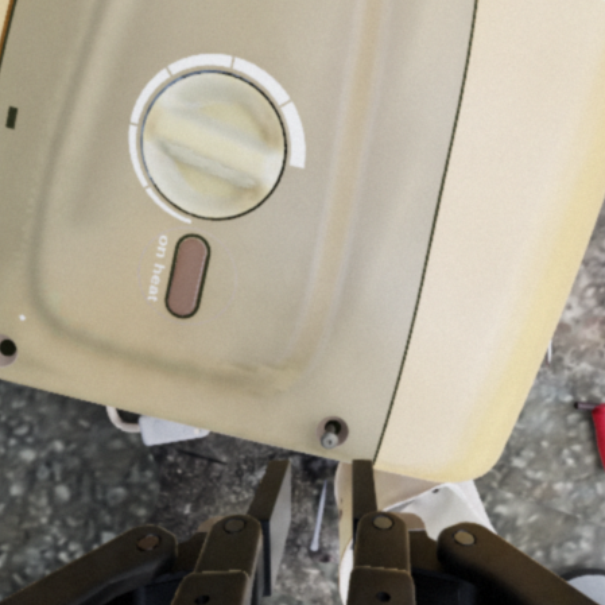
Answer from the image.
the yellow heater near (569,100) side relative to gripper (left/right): right
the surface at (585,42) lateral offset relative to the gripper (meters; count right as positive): +0.10
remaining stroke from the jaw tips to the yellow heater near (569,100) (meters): 0.04
